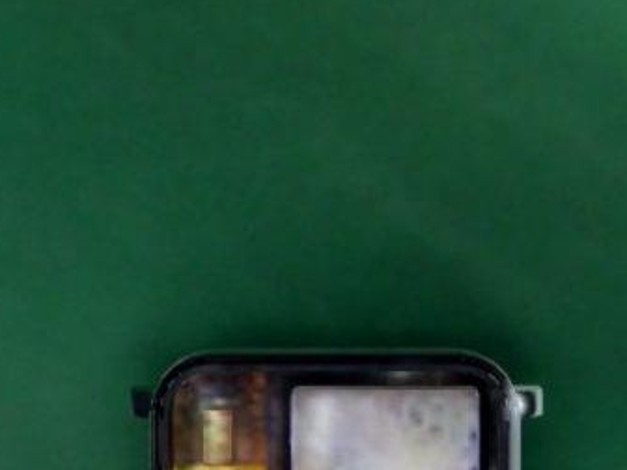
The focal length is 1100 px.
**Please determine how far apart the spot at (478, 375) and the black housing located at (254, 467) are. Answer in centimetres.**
Around 3.1 cm.

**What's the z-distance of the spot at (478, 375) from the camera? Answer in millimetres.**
Looks like 133 mm.

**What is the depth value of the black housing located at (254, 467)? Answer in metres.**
The black housing located at (254, 467) sits about 0.139 m away.

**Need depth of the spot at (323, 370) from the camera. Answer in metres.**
Roughly 0.134 m from the viewpoint.

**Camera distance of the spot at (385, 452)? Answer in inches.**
5.4 in from the camera.

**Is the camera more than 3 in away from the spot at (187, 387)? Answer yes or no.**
Yes

